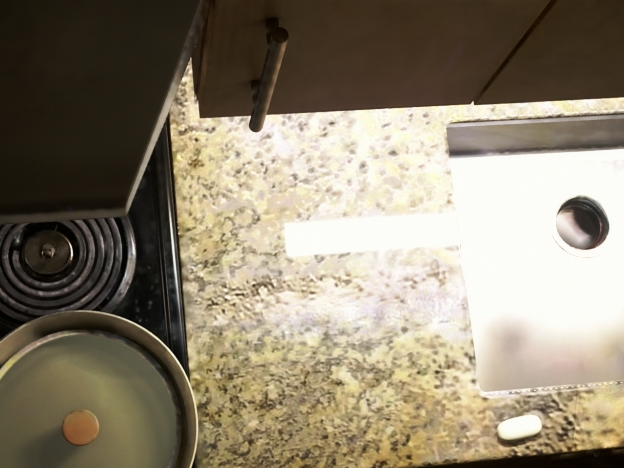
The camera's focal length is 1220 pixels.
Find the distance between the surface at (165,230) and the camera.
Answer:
It's 1.60 m away.
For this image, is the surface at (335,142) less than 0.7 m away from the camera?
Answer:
No
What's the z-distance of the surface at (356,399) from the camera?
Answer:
Maybe 1.65 m.
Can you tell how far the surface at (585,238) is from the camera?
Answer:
Depth: 1.96 m.
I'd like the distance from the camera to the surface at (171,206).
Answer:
1.61 m or so.
